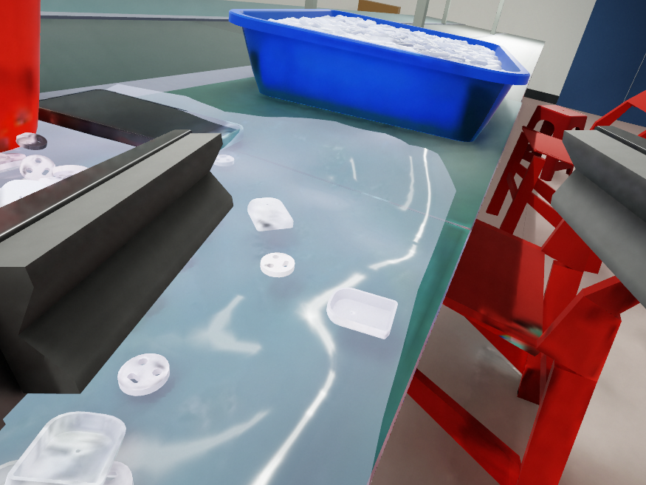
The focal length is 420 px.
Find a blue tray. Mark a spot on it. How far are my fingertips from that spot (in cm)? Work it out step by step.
Where the fingertips would meet: at (389, 150), depth ≈ 11.8 cm
Blue tray: at (359, 75), depth ≈ 50.3 cm
Ahead = object depth - fingertip depth = 50.3 - 11.8 = 38.5 cm
Right of the fingertips ≈ -2.1 cm
Down from the fingertips ≈ -15.4 cm
Distance = √(ahead² + right² + down²) = √(38.5² + (-2.1)² + (-15.4)²) = 41.5 cm
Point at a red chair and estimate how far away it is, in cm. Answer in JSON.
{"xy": [568, 344], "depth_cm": 70.2}
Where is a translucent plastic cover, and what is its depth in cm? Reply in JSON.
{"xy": [89, 455], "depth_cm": 12.9}
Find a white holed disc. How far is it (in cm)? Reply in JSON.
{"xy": [154, 381], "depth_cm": 15.8}
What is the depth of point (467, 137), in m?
0.53
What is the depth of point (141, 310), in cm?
6.7
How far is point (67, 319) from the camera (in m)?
0.06
